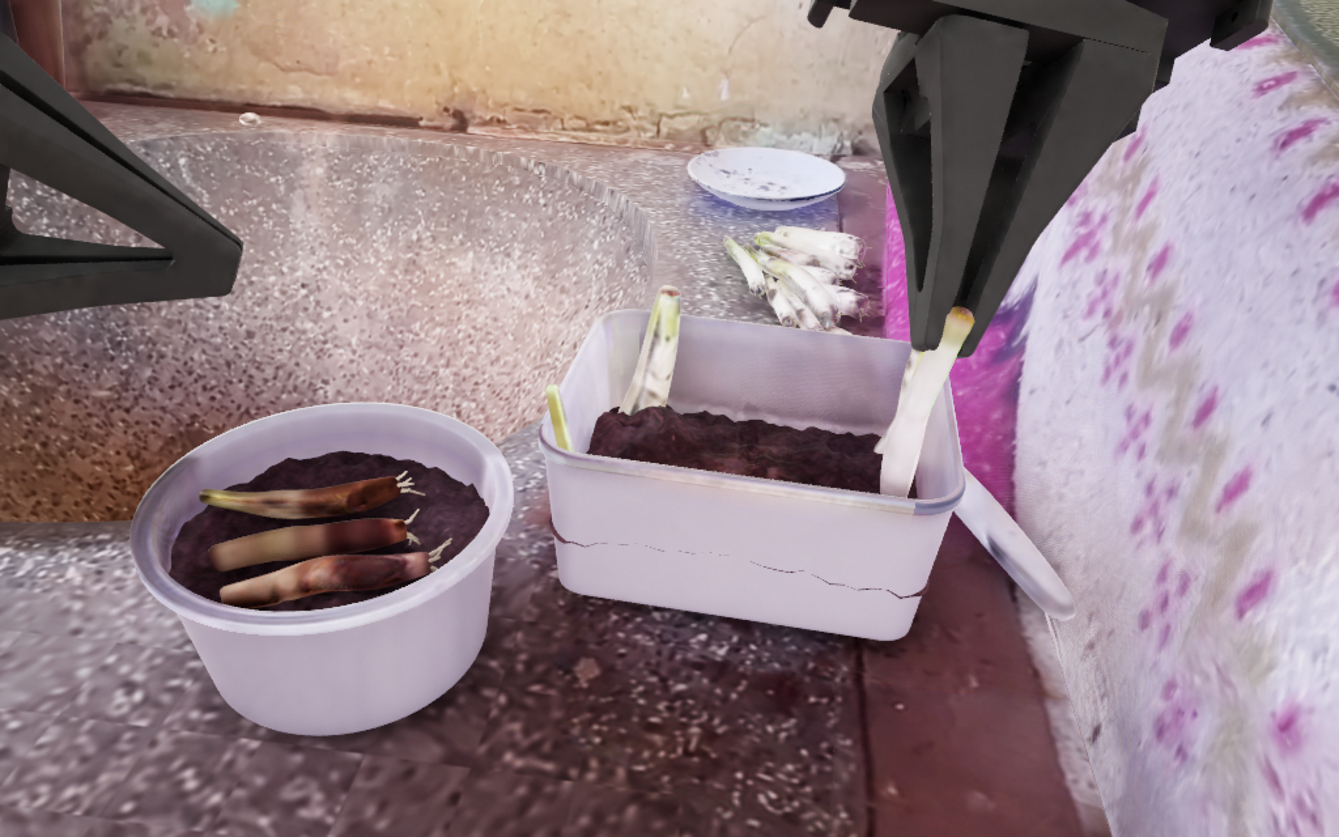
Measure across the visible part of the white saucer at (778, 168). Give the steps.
Physical span ~ 10.5 cm
Edge pixels: (693, 179), (847, 179)
Apparent span = 847 - 693 = 154 px
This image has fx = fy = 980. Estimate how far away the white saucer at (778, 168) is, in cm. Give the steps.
Distance from the camera = focal length * physical span / apparent span = 980 * 10.5 / 154 = 66.8 cm
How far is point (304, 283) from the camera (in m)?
0.753
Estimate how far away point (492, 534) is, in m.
0.266
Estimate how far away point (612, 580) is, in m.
0.312
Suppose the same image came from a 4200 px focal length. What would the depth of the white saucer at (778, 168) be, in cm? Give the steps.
Distance from the camera = focal length * physical span / apparent span = 4200 * 10.5 / 154 = 286.4 cm
